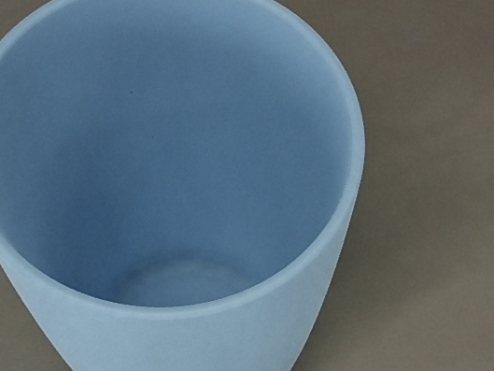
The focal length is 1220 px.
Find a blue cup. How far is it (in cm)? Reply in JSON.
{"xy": [134, 254], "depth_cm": 33.4}
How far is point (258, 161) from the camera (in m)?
0.300
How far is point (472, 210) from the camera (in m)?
0.363
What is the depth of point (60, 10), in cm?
24.8
